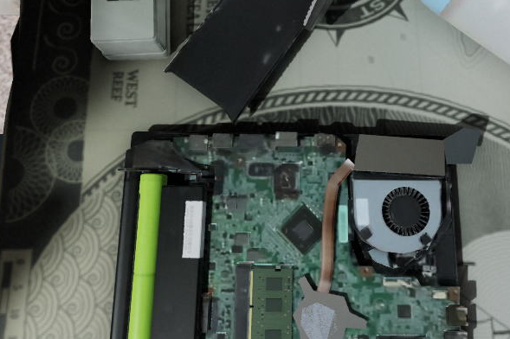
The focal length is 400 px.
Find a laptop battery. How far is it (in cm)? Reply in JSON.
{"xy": [173, 229], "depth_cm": 27.5}
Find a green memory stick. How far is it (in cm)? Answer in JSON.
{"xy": [267, 335], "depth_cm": 26.7}
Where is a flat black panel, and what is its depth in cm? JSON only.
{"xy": [219, 61], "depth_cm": 30.7}
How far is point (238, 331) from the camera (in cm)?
26.7
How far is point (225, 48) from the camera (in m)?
0.31
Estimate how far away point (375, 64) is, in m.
0.33
